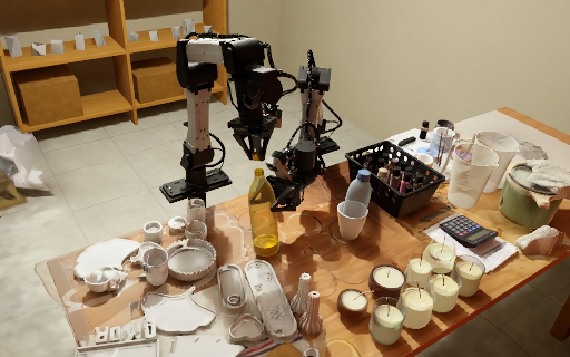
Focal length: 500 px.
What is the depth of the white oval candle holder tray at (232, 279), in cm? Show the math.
True size ≈ 5.9 cm
Edge pixels: (220, 290), (244, 285)
Apparent size = sqrt((244 - 220)^2 + (290 - 285)^2) = 25 px
Distance from the camera = focal length * true size / apparent size = 500 * 5.9 / 25 = 118.0 cm
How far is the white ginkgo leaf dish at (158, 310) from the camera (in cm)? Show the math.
True size ≈ 13.8 cm
Edge pixels: (144, 316), (206, 307)
Apparent size = sqrt((206 - 144)^2 + (316 - 307)^2) = 63 px
Distance from the camera = focal length * true size / apparent size = 500 * 13.8 / 63 = 109.5 cm
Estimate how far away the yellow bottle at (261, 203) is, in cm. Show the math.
True size ≈ 23.3 cm
Edge pixels: (258, 168), (267, 256)
Apparent size = sqrt((267 - 258)^2 + (256 - 168)^2) = 88 px
Distance from the camera = focal length * true size / apparent size = 500 * 23.3 / 88 = 132.4 cm
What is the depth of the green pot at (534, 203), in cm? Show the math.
True size ≈ 17.5 cm
Edge pixels: (506, 177), (549, 220)
Apparent size = sqrt((549 - 506)^2 + (220 - 177)^2) = 61 px
Distance from the camera = focal length * true size / apparent size = 500 * 17.5 / 61 = 143.4 cm
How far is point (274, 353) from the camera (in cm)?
106.5
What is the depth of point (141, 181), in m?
2.967
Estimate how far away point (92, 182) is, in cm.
293.0
